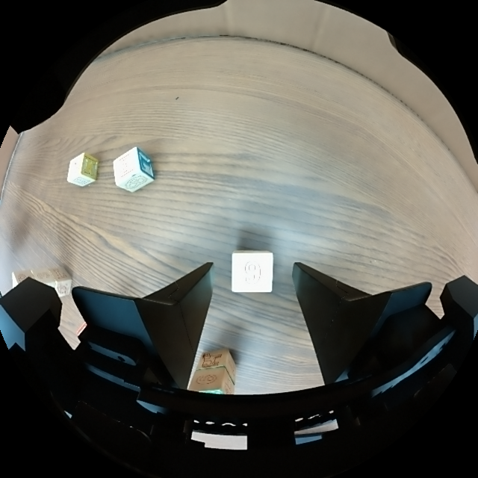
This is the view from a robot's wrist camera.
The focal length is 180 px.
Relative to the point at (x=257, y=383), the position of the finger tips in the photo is higher.
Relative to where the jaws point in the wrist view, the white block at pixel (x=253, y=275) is 0.5 inches down.
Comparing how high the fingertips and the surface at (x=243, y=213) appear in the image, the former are lower.
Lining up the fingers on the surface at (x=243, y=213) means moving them 0.3 inches to the left and 0.9 inches up.
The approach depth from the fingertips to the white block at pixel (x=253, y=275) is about 0.6 inches.
